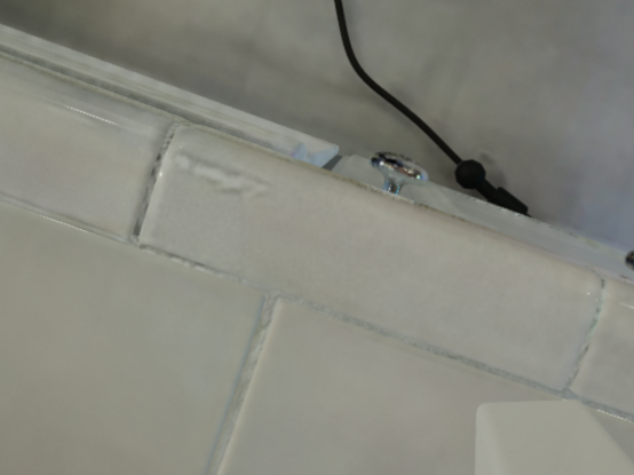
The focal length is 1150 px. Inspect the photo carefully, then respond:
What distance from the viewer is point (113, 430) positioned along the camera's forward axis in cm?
39.8

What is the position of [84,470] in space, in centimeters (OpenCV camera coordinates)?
(-8.0, 8.0, 40.0)

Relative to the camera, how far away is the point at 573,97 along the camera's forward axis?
50.34 inches

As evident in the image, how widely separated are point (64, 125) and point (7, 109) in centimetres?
1.9

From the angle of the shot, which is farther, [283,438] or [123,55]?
[123,55]

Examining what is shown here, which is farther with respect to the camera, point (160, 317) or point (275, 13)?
point (275, 13)

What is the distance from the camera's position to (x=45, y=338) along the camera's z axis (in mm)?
396

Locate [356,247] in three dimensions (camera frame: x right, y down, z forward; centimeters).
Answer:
(1.3, 0.3, 38.6)

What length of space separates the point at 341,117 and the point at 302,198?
3.004 feet

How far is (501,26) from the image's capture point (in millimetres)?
1275

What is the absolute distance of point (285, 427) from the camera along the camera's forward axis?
395 mm

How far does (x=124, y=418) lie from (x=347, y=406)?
7.6cm

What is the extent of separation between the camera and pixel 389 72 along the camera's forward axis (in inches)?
50.62

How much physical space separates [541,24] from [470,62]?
0.292ft

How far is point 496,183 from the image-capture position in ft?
4.239

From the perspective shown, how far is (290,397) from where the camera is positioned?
39.4 cm

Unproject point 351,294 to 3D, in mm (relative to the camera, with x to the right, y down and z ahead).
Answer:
(12, 19, 389)

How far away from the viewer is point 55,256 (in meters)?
0.393

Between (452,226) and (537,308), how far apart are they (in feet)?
0.132

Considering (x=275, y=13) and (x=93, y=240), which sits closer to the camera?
(x=93, y=240)
